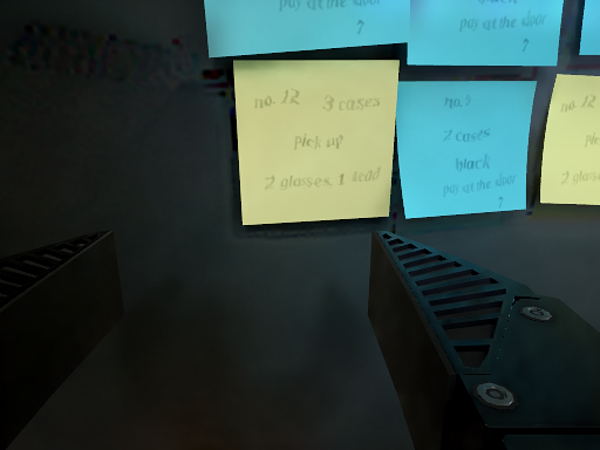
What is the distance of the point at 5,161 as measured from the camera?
0.591ft

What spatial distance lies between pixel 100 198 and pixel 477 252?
21.1 cm

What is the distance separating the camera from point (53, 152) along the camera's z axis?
0.183 m

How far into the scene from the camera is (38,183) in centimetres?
18.6

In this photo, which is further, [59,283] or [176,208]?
[176,208]

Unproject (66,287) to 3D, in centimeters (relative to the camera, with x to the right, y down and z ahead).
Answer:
(-5.4, 1.5, 9.6)

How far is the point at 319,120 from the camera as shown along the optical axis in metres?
0.194

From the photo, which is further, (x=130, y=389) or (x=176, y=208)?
(x=130, y=389)

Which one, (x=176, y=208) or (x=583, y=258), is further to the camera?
(x=583, y=258)

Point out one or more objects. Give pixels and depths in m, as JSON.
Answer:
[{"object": "yellow sticky note", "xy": [302, 151], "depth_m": 0.198}]

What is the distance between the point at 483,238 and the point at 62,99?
230 millimetres

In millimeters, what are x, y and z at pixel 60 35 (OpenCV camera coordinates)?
(-96, -76, 166)

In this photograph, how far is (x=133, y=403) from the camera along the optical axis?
244 mm

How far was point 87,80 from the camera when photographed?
174 millimetres

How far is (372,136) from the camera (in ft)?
0.660

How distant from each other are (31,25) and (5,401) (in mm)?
150

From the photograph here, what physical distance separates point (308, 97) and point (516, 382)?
15.8 centimetres

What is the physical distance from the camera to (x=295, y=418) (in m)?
0.274
